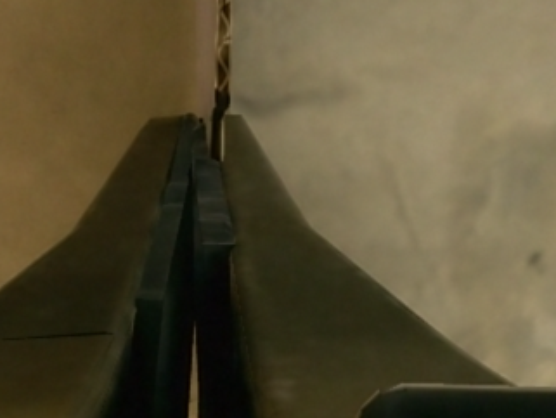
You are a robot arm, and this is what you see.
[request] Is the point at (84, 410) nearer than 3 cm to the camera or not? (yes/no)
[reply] No.
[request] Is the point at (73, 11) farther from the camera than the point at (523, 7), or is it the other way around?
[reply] The point at (523, 7).
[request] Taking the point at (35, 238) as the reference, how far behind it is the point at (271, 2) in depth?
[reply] 3.3 cm.
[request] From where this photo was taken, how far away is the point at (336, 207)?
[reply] 22.6 cm.
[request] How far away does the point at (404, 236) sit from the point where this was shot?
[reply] 23.1 cm.
